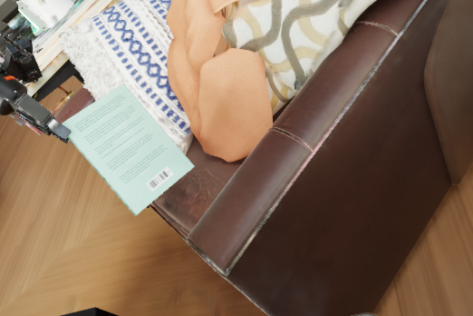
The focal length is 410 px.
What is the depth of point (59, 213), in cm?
207.4
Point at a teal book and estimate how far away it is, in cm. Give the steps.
Position in the image: (160, 163)
Edge pixels: (90, 104), (164, 191)
Span in the image = √((164 - 90)² + (191 - 104)²) = 114 px
Real span ≈ 23.6 cm
Distance from the camera = focal length × real span / span in the image = 410 × 23.6 / 114 = 84.9 cm
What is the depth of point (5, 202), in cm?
241.5
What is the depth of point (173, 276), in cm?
147.8
